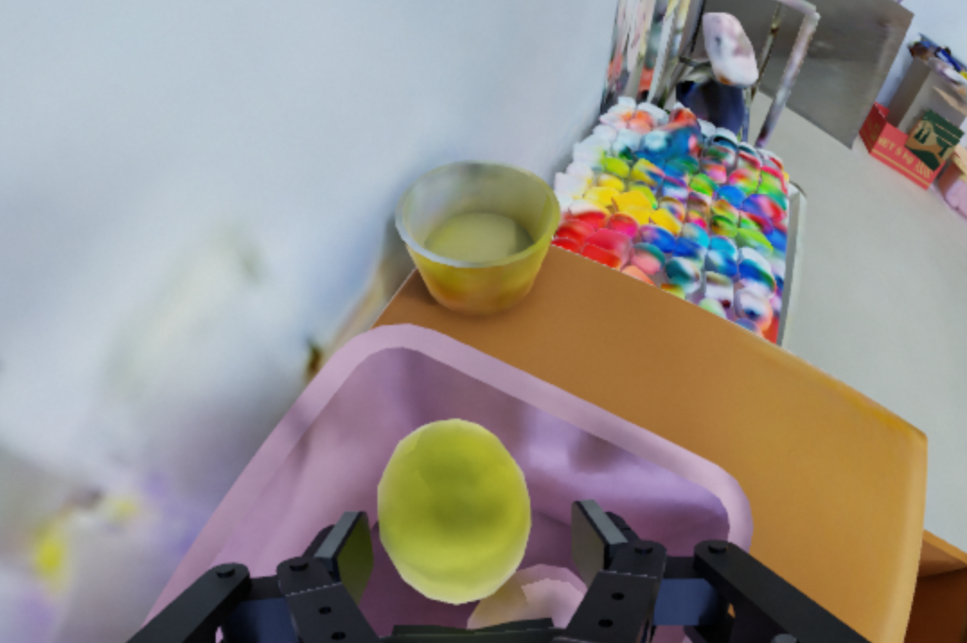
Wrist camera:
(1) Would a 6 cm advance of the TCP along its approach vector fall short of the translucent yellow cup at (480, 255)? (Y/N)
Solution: Y
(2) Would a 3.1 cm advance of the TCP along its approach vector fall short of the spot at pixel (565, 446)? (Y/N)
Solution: N
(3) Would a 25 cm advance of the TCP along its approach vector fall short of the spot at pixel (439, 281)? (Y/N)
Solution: N
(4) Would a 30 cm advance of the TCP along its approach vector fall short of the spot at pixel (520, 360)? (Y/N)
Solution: N
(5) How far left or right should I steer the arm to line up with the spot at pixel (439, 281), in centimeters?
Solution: left: 1.6
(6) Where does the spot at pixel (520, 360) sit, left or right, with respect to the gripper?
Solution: right
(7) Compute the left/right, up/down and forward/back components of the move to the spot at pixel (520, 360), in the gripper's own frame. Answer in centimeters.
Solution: right: 3.0, up: 5.2 and forward: 12.0
